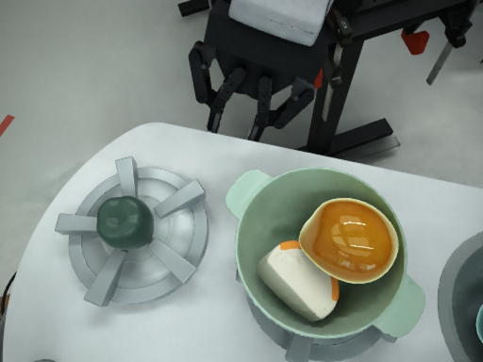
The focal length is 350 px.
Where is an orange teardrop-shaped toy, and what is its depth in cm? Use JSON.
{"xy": [365, 231], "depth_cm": 23.2}
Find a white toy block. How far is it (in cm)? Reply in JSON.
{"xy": [288, 262], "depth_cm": 25.7}
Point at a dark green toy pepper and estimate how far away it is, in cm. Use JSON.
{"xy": [131, 222], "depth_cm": 28.1}
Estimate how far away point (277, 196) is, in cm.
29.1
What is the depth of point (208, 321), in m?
0.304
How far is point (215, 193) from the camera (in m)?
0.352
